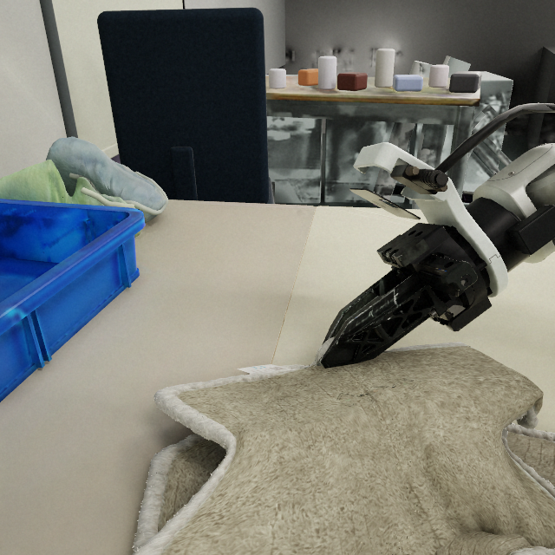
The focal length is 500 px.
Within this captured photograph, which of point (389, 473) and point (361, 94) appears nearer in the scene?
point (389, 473)

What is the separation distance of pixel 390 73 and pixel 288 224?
5.109 feet

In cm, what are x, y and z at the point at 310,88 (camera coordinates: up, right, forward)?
(74.2, 12.8, 196.6)

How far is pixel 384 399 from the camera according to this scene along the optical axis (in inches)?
9.51

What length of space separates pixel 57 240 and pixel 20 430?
0.244 meters

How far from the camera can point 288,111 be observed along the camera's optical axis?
1.910m

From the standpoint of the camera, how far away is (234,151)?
4.362 feet

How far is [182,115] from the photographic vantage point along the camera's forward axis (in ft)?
4.207

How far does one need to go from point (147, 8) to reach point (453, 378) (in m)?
1.844

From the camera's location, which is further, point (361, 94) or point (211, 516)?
point (361, 94)

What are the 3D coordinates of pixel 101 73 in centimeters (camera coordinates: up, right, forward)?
(59.2, -50.9, 144.8)

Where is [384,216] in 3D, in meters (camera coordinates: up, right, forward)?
(0.076, 0.133, 0.619)

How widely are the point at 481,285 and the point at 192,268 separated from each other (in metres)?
0.289

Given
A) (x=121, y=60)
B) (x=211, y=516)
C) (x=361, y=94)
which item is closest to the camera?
(x=211, y=516)

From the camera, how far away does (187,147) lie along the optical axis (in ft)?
4.298

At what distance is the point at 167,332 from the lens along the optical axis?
395 mm

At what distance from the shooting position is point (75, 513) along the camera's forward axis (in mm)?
250

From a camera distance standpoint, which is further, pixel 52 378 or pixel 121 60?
pixel 121 60

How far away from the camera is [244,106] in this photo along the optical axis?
1279 mm

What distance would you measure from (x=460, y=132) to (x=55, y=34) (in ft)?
4.176

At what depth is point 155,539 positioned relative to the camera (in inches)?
7.64

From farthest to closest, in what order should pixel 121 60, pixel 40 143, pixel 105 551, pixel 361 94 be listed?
pixel 361 94, pixel 121 60, pixel 40 143, pixel 105 551

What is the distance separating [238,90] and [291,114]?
2.241 feet
